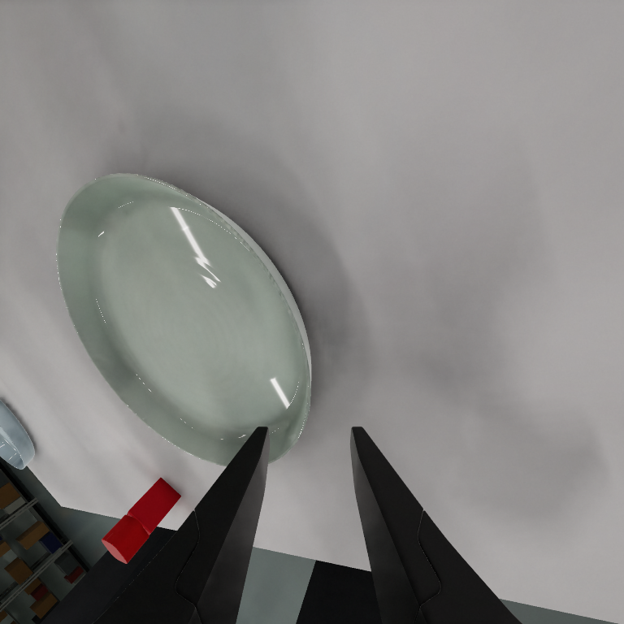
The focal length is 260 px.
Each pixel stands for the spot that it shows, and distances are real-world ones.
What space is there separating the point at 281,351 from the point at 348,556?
183 millimetres

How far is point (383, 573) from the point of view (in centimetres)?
6.4

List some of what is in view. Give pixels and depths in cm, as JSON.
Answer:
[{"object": "red block", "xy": [123, 551], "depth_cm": 23.5}, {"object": "green plate", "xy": [149, 288], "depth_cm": 16.6}]

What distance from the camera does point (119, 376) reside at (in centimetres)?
20.3

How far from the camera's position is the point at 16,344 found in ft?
0.981

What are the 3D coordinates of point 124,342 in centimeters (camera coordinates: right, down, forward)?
(-14.5, 2.4, 20.2)

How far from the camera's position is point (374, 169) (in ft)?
0.316

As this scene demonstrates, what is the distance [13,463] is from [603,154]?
2.652ft

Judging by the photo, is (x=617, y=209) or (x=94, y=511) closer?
(x=617, y=209)

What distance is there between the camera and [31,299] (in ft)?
0.796

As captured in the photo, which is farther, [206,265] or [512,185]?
[206,265]

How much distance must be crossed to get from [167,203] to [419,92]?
12.1cm

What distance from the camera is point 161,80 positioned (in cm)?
11.5

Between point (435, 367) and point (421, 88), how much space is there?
0.104 m

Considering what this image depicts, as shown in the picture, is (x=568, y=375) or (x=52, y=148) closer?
(x=568, y=375)

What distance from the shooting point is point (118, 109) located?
0.423 ft

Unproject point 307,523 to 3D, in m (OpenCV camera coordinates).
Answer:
(-0.004, 0.168, 0.206)

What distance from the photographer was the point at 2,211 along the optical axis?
204 millimetres
